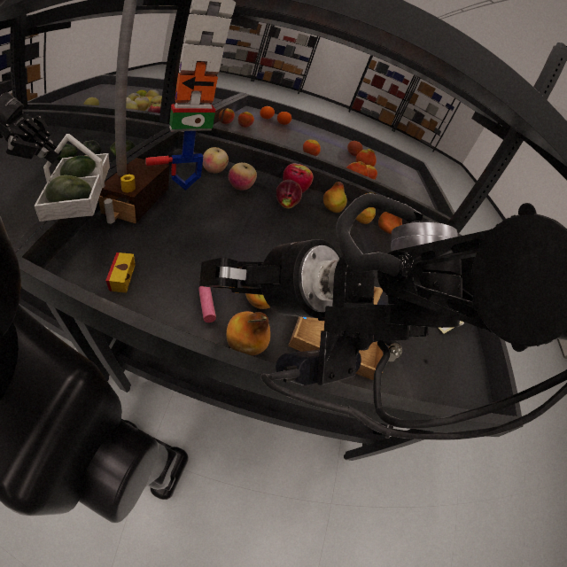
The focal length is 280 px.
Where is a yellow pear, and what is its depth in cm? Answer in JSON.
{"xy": [243, 339], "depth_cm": 43.5}
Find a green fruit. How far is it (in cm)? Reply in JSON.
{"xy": [64, 186], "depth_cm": 36.0}
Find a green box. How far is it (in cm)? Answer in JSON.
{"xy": [205, 120], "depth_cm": 41.8}
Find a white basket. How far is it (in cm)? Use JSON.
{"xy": [78, 209], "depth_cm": 39.1}
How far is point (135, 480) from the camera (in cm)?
21.9
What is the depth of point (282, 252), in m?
0.261
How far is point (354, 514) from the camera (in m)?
0.931
